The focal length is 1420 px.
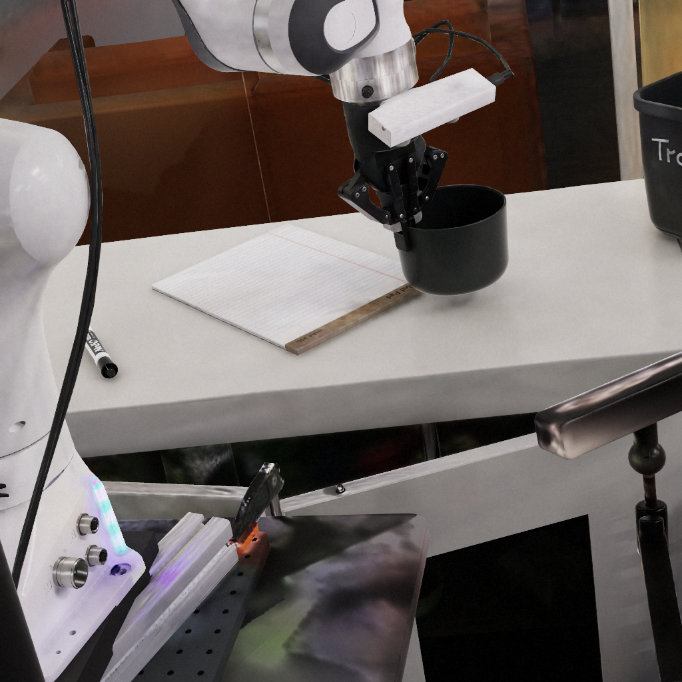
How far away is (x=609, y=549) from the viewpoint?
4.931 ft

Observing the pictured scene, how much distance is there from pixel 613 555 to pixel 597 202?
19.04 inches

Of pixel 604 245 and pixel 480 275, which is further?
pixel 604 245

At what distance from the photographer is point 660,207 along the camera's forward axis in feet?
5.344

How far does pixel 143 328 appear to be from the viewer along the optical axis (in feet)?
5.430

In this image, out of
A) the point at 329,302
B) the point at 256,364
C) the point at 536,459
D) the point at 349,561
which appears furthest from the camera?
the point at 329,302

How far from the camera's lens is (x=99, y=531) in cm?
113.1

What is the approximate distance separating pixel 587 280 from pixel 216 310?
1.394 feet

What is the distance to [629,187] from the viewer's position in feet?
5.917

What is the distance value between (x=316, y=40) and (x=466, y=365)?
36.7cm

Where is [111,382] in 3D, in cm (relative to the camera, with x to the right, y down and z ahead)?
(-24.9, 4.5, 154.4)

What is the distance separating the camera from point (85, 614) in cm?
109.3

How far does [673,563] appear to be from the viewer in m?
1.532

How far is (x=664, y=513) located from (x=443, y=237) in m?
0.507

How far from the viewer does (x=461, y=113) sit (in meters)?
1.401

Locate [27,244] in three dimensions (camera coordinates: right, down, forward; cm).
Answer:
(-21.0, -6.5, 95.3)

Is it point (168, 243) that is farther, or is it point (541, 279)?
point (168, 243)

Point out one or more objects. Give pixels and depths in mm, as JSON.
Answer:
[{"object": "white notepad", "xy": [346, 289], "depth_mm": 1650}, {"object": "black cup", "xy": [450, 248], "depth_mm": 1509}]
